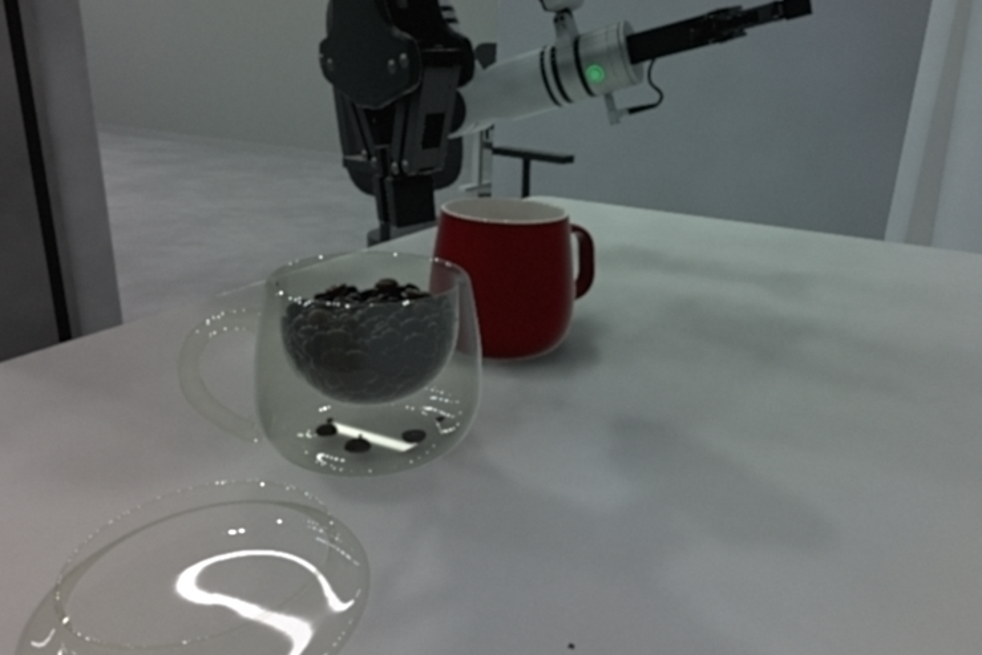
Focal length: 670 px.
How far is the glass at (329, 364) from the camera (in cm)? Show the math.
Real size ≈ 12.1 cm
Edges: (178, 364), (480, 364)
Apparent size = 480 - 178 = 302 px
Distance = focal length * real size / apparent size = 670 * 12.1 / 302 = 26.8 cm
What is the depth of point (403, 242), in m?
0.665
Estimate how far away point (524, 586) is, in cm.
22.5
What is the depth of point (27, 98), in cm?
51.3
